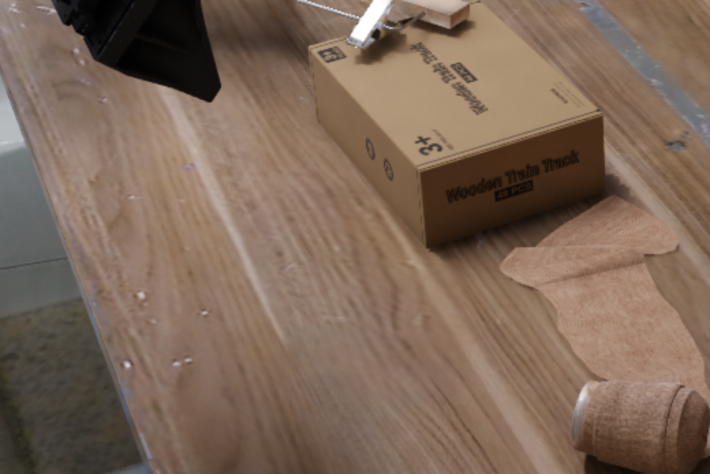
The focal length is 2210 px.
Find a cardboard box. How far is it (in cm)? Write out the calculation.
Location: (458, 170)
Edge pixels: (345, 154), (571, 84)
Apparent size = √((571 - 345)² + (154 - 84)²) = 237 px
True size ≈ 17.7 cm
Depth = focal length × true size / apparent size = 2210 × 17.7 / 237 = 165.1 cm
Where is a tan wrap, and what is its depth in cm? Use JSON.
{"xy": [605, 264], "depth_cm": 149.0}
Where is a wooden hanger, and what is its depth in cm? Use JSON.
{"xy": [381, 3], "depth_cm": 162.9}
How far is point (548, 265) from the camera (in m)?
1.493
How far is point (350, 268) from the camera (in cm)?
151.0
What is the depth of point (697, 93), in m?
1.685
